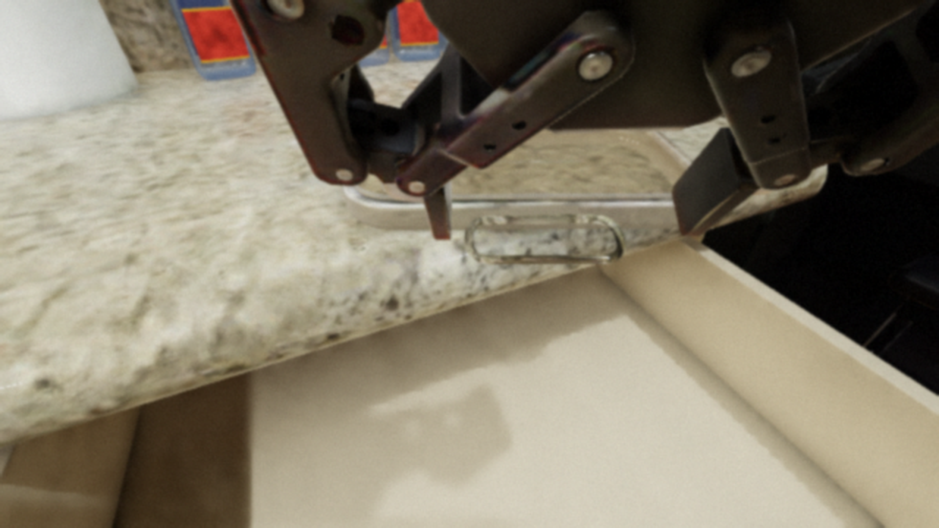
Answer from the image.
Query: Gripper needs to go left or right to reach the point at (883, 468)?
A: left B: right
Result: B
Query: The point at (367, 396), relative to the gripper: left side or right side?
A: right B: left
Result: B
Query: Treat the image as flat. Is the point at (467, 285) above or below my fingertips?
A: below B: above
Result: A
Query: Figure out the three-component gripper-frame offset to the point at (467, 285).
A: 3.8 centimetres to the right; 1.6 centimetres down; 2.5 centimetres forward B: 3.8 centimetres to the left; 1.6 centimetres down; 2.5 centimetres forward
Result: B
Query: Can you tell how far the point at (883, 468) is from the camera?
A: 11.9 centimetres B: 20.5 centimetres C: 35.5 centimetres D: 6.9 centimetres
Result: B
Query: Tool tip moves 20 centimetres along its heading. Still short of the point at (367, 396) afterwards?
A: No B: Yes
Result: A
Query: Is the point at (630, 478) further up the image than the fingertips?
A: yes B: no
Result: B
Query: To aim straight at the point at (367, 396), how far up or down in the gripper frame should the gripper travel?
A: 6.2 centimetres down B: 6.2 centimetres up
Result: A
